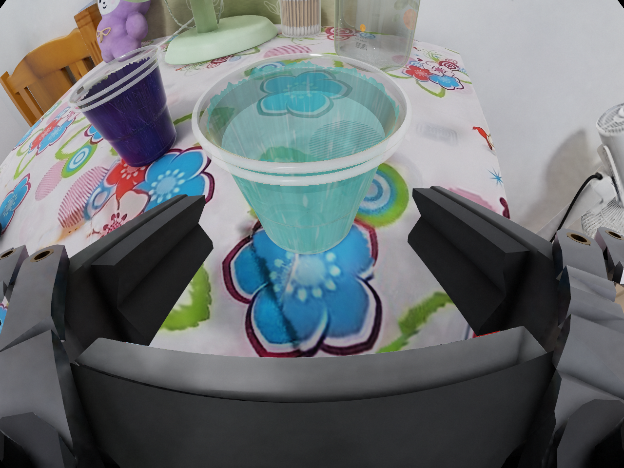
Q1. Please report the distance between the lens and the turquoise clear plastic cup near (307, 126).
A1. 5.2 inches

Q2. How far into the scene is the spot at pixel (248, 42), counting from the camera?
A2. 11.1 inches

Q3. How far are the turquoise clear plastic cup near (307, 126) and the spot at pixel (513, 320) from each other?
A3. 4.9 inches

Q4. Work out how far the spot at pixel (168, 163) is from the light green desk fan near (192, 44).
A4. 8.9 inches

